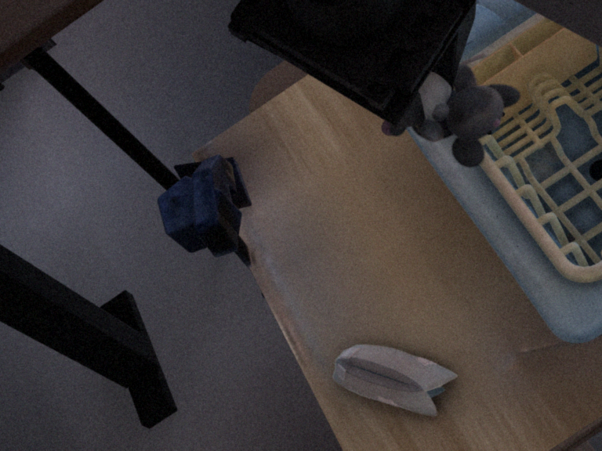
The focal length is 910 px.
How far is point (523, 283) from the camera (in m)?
0.55
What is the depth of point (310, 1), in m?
0.38
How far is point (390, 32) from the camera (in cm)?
42.9
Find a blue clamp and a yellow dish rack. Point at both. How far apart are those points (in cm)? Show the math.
Blue clamp: at (194, 215), depth ≈ 67.4 cm
Yellow dish rack: at (541, 66), depth ≈ 62.0 cm
Offset in the image plane ≈ 26.5 cm
Depth offset = 67.4 - 62.0 = 5.4 cm
Straight-line distance = √(offset in the image plane² + depth offset²) = √(26.5² + 5.4²) = 27.0 cm
